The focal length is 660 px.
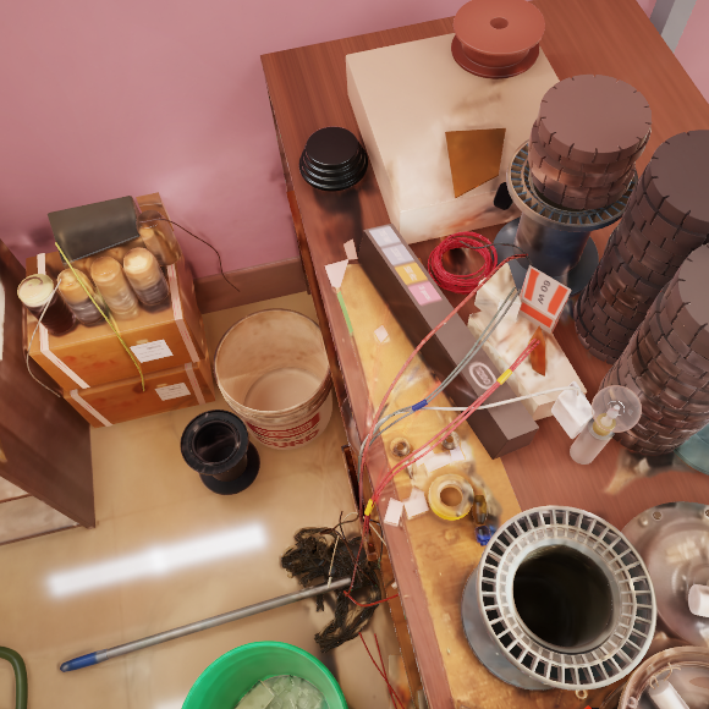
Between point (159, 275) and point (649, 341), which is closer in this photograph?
point (649, 341)

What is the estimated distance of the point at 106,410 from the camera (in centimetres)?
168.1

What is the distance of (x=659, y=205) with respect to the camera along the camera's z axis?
0.68 metres

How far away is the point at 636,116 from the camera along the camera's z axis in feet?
2.51

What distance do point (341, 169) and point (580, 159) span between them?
418 millimetres

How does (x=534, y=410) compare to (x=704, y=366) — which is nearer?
(x=704, y=366)

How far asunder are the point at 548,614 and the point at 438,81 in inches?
31.84

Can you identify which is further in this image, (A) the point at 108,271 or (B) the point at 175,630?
(B) the point at 175,630

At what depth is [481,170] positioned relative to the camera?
3.206 ft

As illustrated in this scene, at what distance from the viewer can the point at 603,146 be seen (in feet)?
2.46

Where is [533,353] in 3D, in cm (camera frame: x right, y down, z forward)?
(23.3, -0.1, 86.2)

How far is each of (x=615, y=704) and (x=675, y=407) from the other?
320 mm

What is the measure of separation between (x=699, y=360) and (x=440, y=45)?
0.72 metres

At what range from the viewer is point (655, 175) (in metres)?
0.68

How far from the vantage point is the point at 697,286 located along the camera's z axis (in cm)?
63.6

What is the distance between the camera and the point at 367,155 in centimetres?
110.8

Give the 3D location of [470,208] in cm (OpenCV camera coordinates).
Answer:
(17.1, -21.6, 98.4)
